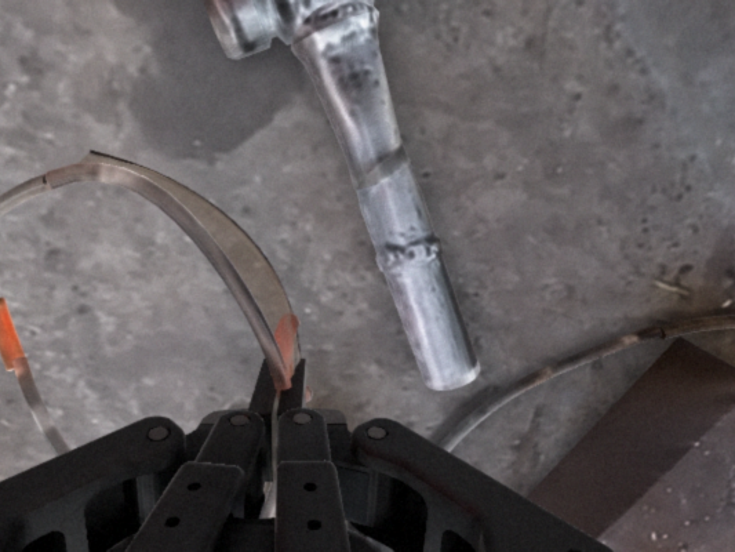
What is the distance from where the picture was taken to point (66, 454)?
0.311ft

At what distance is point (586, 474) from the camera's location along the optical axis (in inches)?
11.14

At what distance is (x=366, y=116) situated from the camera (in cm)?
21.3

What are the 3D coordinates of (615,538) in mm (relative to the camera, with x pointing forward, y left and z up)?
(254, -129, -137)

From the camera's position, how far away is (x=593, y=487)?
27.4 centimetres

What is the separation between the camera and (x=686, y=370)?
27.2cm

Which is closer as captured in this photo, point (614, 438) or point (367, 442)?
point (367, 442)

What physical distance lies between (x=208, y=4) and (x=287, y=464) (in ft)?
0.619

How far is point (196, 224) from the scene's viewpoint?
0.395ft

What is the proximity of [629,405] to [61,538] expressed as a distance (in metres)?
0.294

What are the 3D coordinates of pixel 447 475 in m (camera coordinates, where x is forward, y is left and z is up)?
(0.098, -0.016, -0.041)

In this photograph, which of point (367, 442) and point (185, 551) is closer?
point (185, 551)

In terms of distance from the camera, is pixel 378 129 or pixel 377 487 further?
pixel 378 129

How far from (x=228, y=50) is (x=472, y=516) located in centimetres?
20.3

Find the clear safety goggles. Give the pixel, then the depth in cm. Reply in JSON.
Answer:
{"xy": [232, 254], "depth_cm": 13.2}

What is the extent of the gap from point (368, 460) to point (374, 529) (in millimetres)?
20

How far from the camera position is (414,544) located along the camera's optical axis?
0.357 ft

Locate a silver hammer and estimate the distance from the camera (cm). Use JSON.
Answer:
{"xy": [339, 62], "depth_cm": 20.5}

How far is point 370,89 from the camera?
0.211 m
